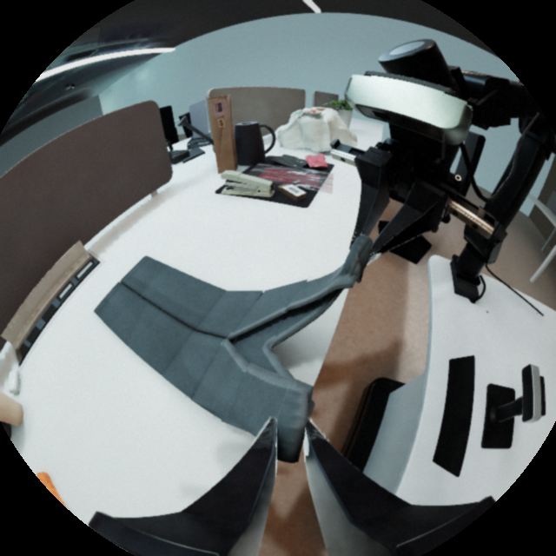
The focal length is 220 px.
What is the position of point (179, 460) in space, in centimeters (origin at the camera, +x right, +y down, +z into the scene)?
(-12.0, 22.3, 17.6)

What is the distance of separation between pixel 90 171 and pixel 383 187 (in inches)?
26.14

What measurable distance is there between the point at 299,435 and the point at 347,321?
115.7cm

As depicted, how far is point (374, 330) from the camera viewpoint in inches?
43.28

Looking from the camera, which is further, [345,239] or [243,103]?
[243,103]

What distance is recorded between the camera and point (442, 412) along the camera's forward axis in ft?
0.645

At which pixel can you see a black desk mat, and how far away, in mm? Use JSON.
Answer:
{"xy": [310, 193], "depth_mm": 576}

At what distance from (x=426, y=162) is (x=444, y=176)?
2.1 cm

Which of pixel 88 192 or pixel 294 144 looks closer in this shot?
pixel 88 192

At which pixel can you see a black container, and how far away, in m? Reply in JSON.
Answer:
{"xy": [245, 152], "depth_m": 0.703}

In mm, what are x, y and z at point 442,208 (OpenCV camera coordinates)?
(120, -50, 119)

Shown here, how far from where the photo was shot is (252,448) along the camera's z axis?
0.190 ft

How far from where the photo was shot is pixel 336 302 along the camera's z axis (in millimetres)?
333

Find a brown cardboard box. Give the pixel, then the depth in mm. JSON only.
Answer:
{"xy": [218, 104], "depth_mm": 513}

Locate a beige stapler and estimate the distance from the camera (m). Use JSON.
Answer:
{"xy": [248, 186], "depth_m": 0.559}

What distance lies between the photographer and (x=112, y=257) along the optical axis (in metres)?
0.421

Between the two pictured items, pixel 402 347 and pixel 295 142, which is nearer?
pixel 295 142

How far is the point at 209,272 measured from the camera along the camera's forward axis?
381mm

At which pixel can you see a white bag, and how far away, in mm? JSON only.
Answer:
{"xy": [317, 138], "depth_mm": 808}

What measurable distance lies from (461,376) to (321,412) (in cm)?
76.4

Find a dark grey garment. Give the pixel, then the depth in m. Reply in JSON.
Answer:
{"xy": [230, 384], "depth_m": 0.165}

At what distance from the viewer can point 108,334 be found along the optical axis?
0.941ft

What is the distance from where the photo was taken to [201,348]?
249 millimetres
